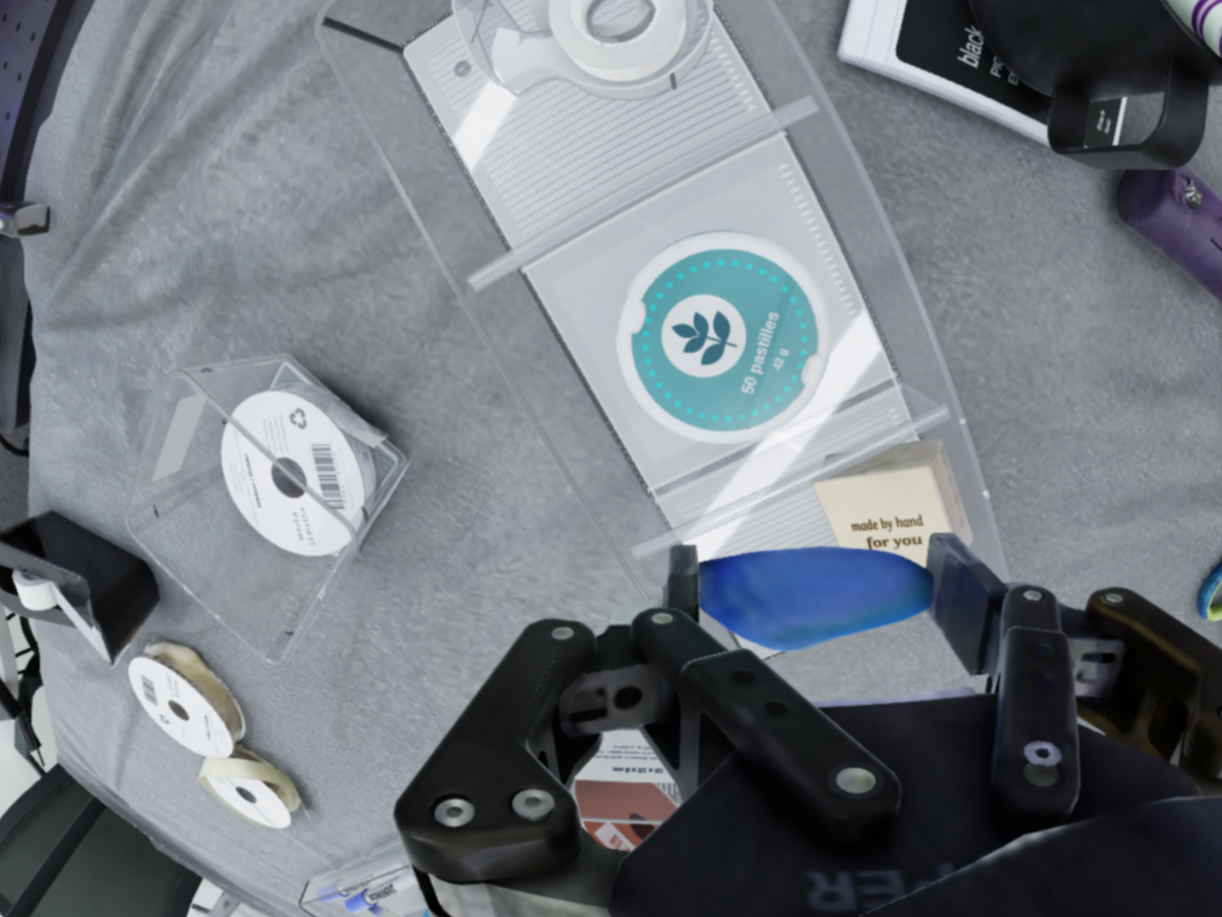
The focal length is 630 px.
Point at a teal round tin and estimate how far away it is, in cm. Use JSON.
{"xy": [766, 330], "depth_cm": 22.0}
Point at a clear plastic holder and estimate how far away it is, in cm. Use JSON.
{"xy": [273, 614], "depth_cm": 24.7}
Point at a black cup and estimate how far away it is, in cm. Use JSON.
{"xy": [1046, 15], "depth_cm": 13.1}
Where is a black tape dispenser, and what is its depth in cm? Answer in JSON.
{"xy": [99, 599], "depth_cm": 26.9}
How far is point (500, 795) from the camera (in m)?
0.070
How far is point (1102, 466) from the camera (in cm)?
25.4
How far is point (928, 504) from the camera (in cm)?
21.4
